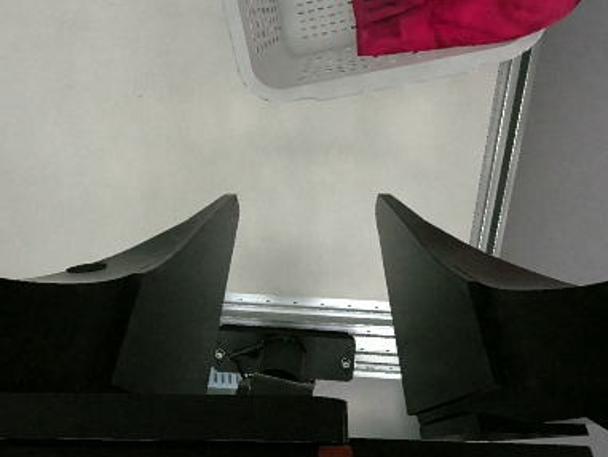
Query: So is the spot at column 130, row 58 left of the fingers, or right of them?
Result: left
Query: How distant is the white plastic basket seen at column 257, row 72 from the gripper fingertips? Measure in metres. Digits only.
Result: 0.21
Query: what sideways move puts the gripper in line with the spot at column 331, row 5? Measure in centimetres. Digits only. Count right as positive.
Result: 2
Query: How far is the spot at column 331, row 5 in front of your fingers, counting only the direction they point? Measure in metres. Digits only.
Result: 0.31
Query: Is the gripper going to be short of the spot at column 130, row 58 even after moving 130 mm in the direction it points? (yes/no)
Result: Yes
